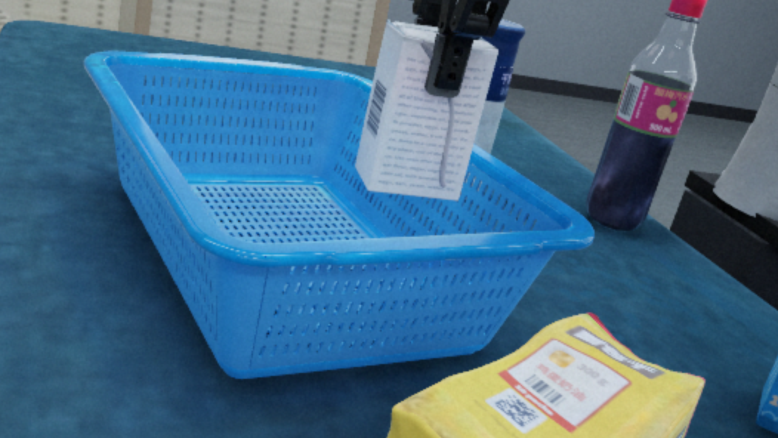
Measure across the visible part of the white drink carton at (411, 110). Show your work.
Physical span: about 7.3 cm
Edge pixels: (368, 100), (477, 126)
Apparent span = sqrt((477 - 368)^2 + (126 - 100)^2) = 112 px
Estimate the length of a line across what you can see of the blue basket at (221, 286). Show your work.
Physical span: about 30.1 cm
Edge pixels: (139, 215), (582, 215)
Apparent span = 582 - 139 = 443 px
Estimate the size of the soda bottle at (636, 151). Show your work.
Physical span: about 21.8 cm
Edge pixels: (611, 229), (683, 15)
Apparent span = sqrt((683 - 611)^2 + (229 - 15)^2) = 226 px
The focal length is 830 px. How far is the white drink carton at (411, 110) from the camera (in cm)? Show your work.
Depth = focal length * physical span / apparent span = 830 * 7.3 / 112 = 54.1 cm
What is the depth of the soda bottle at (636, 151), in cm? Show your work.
Depth = focal length * physical span / apparent span = 830 * 21.8 / 226 = 80.1 cm
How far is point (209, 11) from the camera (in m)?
1.48
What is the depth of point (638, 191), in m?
0.81
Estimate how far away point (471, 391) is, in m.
0.34
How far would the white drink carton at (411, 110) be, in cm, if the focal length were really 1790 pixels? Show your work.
Depth = focal length * physical span / apparent span = 1790 * 7.3 / 112 = 116.7 cm
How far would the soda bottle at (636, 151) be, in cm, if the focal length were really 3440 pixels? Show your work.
Depth = focal length * physical span / apparent span = 3440 * 21.8 / 226 = 331.8 cm
